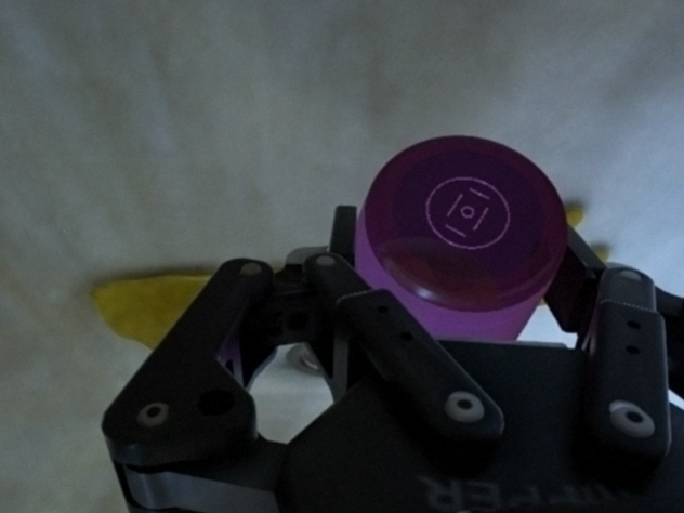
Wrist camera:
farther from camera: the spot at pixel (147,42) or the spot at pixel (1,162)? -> spot at pixel (1,162)
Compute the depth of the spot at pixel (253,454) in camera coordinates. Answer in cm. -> 7.9
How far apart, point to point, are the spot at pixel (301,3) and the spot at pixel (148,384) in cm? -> 13.1
